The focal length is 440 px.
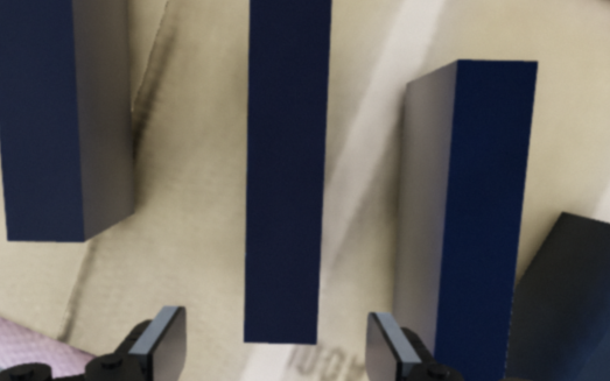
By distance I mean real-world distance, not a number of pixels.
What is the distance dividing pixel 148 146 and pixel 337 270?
0.141 meters

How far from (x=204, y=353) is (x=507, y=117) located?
0.223m

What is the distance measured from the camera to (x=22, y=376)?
0.304 feet

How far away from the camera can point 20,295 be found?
0.881ft

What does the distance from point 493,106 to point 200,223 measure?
0.174 meters

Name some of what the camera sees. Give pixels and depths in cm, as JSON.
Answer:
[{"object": "dark blue box", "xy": [289, 283], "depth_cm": 19.8}]

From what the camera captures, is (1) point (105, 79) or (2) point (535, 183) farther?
(2) point (535, 183)

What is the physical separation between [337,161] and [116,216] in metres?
0.132

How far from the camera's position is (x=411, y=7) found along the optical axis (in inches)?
10.40

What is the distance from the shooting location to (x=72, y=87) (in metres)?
0.183

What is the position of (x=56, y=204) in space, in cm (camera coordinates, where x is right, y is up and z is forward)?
(-11.0, -0.6, 18.8)

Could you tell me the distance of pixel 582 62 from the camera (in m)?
0.274

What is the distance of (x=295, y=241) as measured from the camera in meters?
0.196

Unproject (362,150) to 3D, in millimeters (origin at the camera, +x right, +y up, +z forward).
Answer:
(34, 24, 272)

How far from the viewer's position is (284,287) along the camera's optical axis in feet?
0.651

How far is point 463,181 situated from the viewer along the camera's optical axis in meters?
0.198

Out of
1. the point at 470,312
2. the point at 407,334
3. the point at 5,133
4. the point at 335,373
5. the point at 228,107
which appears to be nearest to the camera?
the point at 407,334

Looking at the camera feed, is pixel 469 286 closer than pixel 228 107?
Yes
